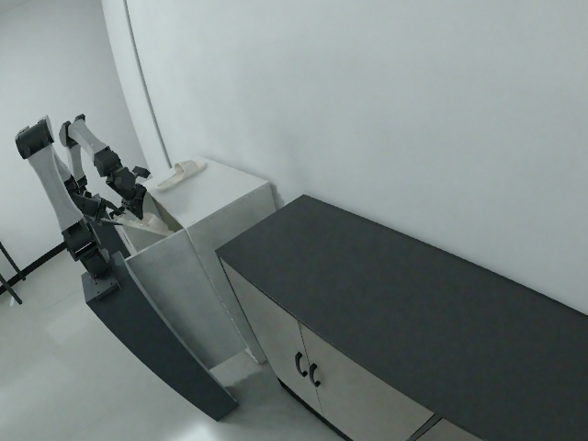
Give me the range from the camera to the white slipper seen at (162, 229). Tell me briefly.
Somewhere near 36.8 in.
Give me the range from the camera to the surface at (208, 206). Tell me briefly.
Somewhere near 34.1 in.
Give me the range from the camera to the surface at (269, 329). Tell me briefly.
Somewhere near 26.8 in.
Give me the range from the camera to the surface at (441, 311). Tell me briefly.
Somewhere near 16.9 in.
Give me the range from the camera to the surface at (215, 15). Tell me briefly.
Somewhere near 27.8 in.
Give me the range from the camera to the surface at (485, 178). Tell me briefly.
Somewhere near 16.1 in.
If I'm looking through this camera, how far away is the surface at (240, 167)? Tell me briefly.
Close to 42.4 in.
